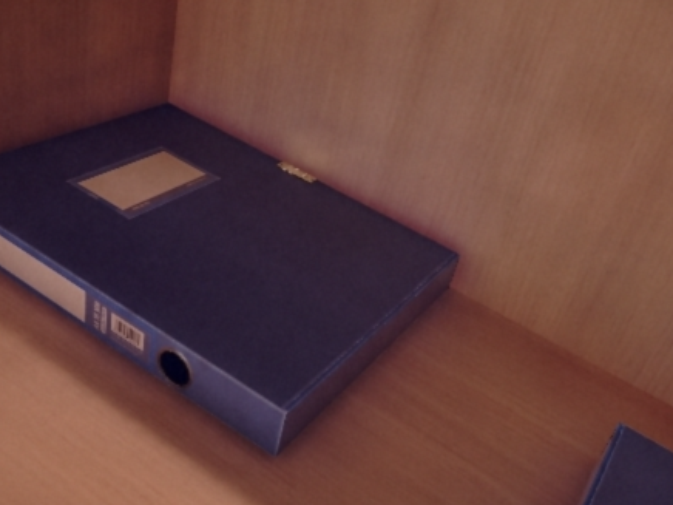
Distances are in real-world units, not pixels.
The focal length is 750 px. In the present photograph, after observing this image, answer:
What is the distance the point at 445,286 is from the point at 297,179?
0.506ft

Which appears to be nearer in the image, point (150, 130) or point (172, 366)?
point (172, 366)

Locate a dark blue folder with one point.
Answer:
(121, 249)

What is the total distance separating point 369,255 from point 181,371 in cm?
17.4

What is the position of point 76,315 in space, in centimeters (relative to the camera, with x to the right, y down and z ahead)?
(-16.6, 4.1, 49.5)

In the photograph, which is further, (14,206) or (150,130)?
(150,130)

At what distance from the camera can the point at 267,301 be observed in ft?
1.628

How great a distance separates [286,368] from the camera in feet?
1.472

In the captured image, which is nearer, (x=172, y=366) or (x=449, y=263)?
(x=172, y=366)

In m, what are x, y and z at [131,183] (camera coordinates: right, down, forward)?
(-0.154, -0.053, 0.580)

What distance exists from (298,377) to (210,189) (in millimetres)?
210

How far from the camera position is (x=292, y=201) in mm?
607

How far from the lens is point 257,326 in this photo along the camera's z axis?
0.474 metres

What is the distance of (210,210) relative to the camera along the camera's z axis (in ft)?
1.875

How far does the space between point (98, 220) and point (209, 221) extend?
0.076 metres

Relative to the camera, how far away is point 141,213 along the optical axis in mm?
549

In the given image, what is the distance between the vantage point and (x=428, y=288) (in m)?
0.558

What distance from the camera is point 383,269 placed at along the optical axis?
554mm
